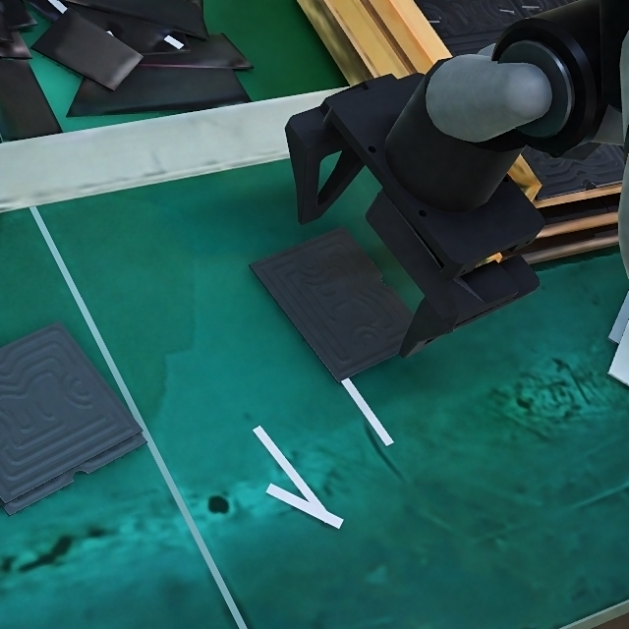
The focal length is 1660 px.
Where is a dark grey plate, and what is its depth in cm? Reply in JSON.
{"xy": [15, 504], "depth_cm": 74.0}
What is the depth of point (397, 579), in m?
0.795
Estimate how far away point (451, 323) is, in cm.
77.4
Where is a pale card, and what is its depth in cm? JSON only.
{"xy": [616, 337], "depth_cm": 93.8}
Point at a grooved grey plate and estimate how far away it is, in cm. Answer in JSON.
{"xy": [340, 305], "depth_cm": 87.6}
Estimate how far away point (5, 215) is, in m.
0.833
